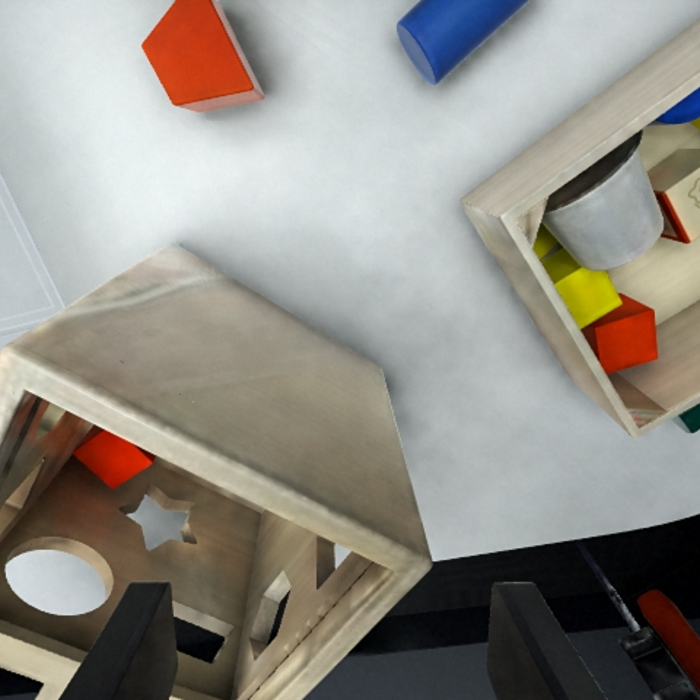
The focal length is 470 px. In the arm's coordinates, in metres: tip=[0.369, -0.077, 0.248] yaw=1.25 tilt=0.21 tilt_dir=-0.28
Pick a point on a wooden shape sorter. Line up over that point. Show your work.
Wooden shape sorter: pixel (266, 452)
Going straight down, the gripper lands at: (323, 307)
Offset right in the picture ~ -0.018 m
Offset up in the picture ~ -0.002 m
Picture right, in the arm's axes = (cos(yaw), sin(yaw)) = (cos(1.25), sin(1.25)) = (0.315, 0.949)
Picture up, in the arm's axes = (-sin(yaw), cos(yaw)) = (-0.949, 0.315)
Move = offset right * picture right + offset up * picture up = -0.018 * (0.315, 0.949) + (-0.002) * (-0.949, 0.315) = (-0.004, -0.018) m
Target = tip + move = (0.369, -0.077) + (-0.004, -0.018) = (0.365, -0.095) m
Length of the move = sqrt((-0.004)**2 + (-0.018)**2) = 0.018 m
Lined up before moving (within 0.02 m)? 0.018 < 0.02, so yes
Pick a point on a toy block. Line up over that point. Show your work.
Toy block: pixel (697, 178)
Going straight down, the gripper lands at: (323, 307)
Offset right in the picture ~ 0.164 m
Offset up in the picture ~ 0.070 m
Picture right, in the arm's axes = (cos(yaw), sin(yaw)) = (cos(1.25), sin(1.25)) = (0.315, 0.949)
Picture up, in the arm's axes = (-sin(yaw), cos(yaw)) = (-0.949, 0.315)
Move = offset right * picture right + offset up * picture up = 0.164 * (0.315, 0.949) + 0.070 * (-0.949, 0.315) = (-0.015, 0.178) m
Target = tip + move = (0.369, -0.077) + (-0.015, 0.178) = (0.354, 0.101) m
Length of the move = sqrt((-0.015)**2 + 0.178**2) = 0.179 m
Lined up before moving (within 0.02 m)? 0.179 >= 0.02, so no
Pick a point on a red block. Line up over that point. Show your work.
Red block: pixel (188, 43)
Going straight down, the gripper lands at: (323, 307)
Offset right in the picture ~ -0.050 m
Offset up in the picture ~ 0.119 m
Picture right, in the arm's axes = (cos(yaw), sin(yaw)) = (cos(1.25), sin(1.25)) = (0.315, 0.949)
Picture up, in the arm's axes = (-sin(yaw), cos(yaw)) = (-0.949, 0.315)
Move = offset right * picture right + offset up * picture up = -0.050 * (0.315, 0.949) + 0.119 * (-0.949, 0.315) = (-0.129, -0.010) m
Target = tip + move = (0.369, -0.077) + (-0.129, -0.010) = (0.240, -0.087) m
Length of the move = sqrt((-0.129)**2 + (-0.010)**2) = 0.129 m
Lined up before moving (within 0.02 m)? 0.129 >= 0.02, so no
